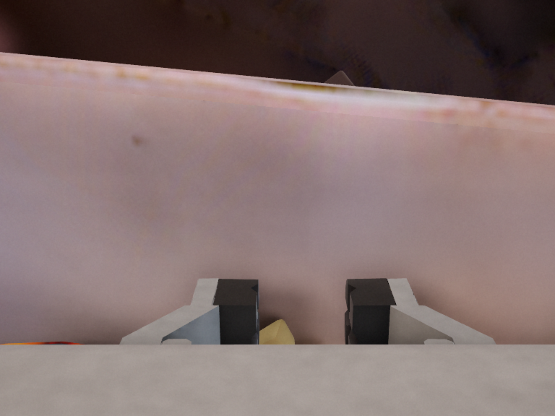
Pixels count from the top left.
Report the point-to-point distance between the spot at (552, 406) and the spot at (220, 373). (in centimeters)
4.9cm
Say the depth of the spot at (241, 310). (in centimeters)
14.6cm
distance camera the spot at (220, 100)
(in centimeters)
17.1cm
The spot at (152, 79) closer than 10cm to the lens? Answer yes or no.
No
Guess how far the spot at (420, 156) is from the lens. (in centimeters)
17.5cm
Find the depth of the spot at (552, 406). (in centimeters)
9.4cm
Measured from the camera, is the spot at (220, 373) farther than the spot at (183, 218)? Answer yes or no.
No
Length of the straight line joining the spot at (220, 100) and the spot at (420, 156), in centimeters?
5.5cm
